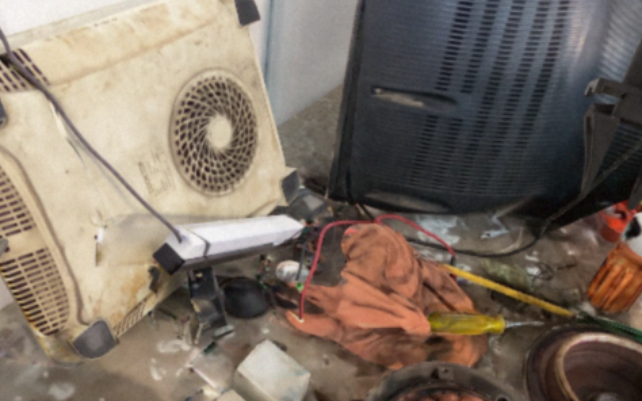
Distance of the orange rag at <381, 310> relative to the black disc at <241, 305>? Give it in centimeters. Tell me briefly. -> I'd say 16.0 centimetres.
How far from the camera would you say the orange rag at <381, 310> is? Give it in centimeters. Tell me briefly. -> It's about 60.1 centimetres away.
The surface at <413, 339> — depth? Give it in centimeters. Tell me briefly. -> 60.6 centimetres or so.
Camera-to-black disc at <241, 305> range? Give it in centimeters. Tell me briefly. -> 64.1 centimetres from the camera.
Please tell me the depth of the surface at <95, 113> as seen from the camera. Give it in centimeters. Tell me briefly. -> It's about 50.5 centimetres away.
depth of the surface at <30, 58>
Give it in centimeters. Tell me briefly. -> I'd say 47.2 centimetres.
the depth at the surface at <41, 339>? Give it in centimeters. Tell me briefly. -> Roughly 51.3 centimetres from the viewpoint.
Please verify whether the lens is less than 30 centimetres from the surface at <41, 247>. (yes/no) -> No.
